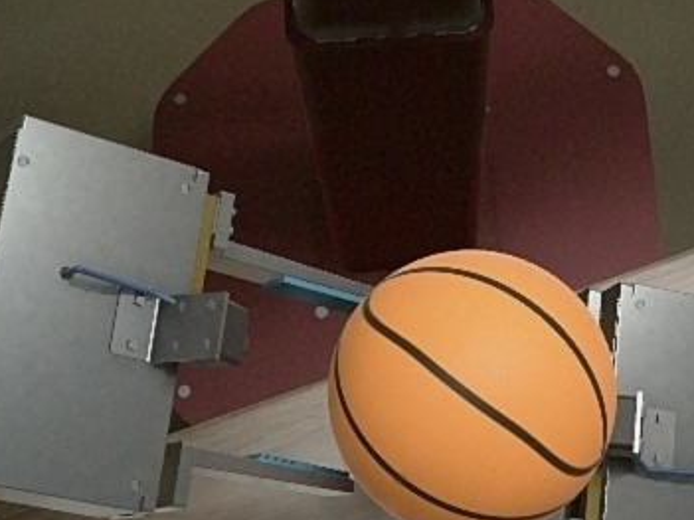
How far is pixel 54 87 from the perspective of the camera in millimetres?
1900

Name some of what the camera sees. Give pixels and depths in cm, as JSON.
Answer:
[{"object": "orange ball", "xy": [445, 428], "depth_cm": 55.8}]

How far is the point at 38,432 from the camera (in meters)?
0.557

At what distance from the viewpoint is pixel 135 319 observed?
584 mm

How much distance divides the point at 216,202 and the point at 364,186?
606 mm

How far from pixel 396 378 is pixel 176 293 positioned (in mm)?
99

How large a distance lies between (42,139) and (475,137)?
1.945 feet

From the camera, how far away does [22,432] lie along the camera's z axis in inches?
21.82

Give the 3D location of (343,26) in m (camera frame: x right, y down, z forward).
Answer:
(-0.003, -0.152, 0.951)

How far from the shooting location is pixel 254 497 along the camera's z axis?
0.874 m

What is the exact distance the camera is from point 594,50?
1.530 meters

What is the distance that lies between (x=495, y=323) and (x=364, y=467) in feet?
0.262

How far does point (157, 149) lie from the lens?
1527mm

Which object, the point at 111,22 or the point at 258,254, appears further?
the point at 111,22

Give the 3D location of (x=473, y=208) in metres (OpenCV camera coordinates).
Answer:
(0.112, -0.046, 1.297)

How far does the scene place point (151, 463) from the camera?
0.578m

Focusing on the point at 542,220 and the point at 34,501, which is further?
the point at 542,220

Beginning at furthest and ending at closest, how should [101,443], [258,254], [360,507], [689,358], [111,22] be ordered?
[111,22] > [360,507] > [689,358] > [258,254] > [101,443]
